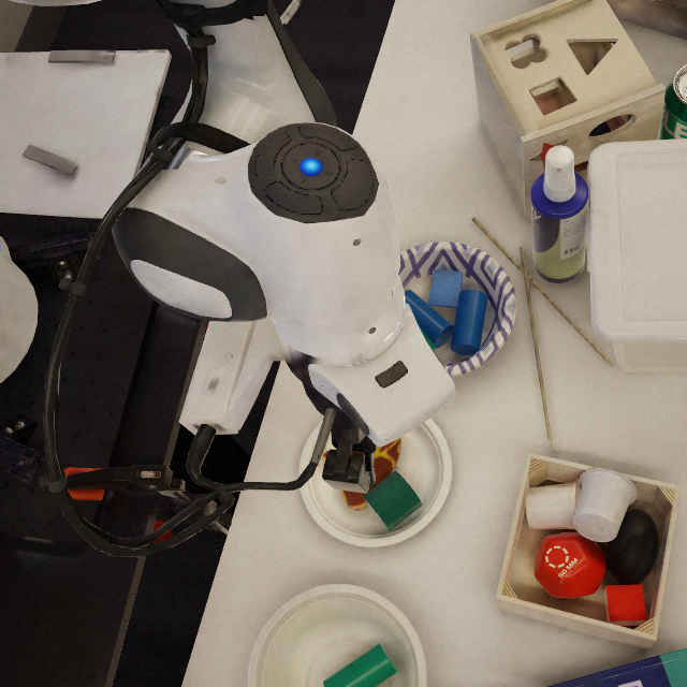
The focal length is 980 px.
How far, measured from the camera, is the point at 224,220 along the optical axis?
0.546 m

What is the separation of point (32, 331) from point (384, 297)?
399 mm

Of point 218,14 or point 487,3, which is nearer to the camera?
point 218,14

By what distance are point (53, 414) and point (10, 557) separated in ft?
1.176

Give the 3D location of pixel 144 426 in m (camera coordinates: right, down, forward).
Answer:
(-0.174, 0.073, 0.856)

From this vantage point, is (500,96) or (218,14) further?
(500,96)

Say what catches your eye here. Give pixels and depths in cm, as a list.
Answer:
- red ball (565, 570): 82.9 cm
- spray bottle (565, 245): 91.5 cm
- black oval toy (640, 550): 82.3 cm
- lidded plastic box (663, 351): 87.5 cm

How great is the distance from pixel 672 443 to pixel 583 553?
15.0cm

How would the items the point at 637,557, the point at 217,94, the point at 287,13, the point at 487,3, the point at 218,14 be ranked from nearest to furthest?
1. the point at 218,14
2. the point at 217,94
3. the point at 637,557
4. the point at 487,3
5. the point at 287,13

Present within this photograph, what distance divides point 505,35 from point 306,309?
52.1 centimetres

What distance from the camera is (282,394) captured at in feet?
3.287

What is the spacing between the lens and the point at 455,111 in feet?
3.612

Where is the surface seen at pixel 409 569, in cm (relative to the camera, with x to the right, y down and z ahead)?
(6.1, 20.9, 90.5)

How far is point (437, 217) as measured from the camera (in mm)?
1050

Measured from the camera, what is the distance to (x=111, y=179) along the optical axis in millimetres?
959

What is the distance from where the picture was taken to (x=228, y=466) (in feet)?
3.940

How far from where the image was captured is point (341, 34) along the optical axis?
7.065 ft

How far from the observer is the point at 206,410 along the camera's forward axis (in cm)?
65.5
